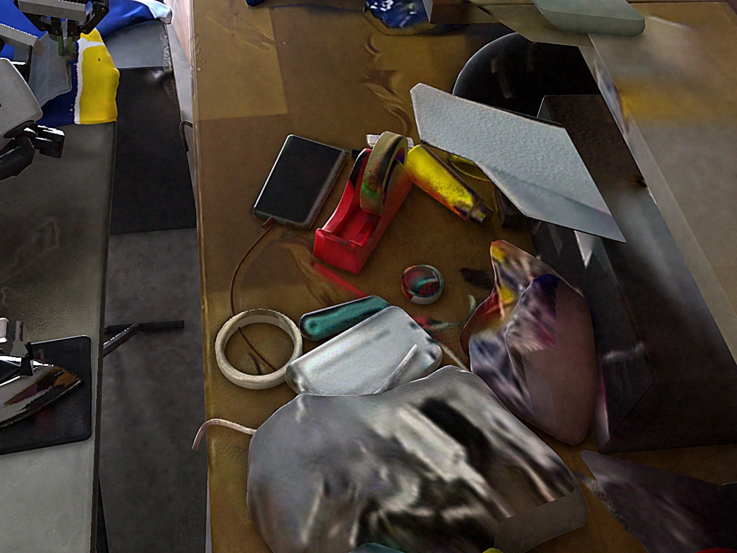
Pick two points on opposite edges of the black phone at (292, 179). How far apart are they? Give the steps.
Real size ≈ 8.0 cm
Opposite edges: (271, 169), (326, 196)
Size in pixels = sqrt((326 - 271)^2 + (196 - 169)^2) = 61 px
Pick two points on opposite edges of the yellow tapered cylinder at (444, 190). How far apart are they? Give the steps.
Real size ≈ 4.0 cm
Opposite edges: (436, 199), (458, 175)
Size in pixels = sqrt((458 - 436)^2 + (199 - 175)^2) = 33 px
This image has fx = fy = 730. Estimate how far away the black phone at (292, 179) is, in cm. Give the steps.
Depth = focal length * real size / size in pixels = 730 * 8.0 / 61 = 95.7 cm
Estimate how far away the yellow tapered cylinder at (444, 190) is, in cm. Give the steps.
Depth = focal length * real size / size in pixels = 730 * 4.0 / 33 = 88.5 cm
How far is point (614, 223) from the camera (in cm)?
67.2
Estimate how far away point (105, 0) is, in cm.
108.3
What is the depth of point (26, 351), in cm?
75.3
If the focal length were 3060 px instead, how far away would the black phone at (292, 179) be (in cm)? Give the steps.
Depth = focal length * real size / size in pixels = 3060 * 8.0 / 61 = 401.3 cm
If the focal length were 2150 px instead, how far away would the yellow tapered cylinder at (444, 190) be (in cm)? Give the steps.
Depth = focal length * real size / size in pixels = 2150 * 4.0 / 33 = 260.6 cm
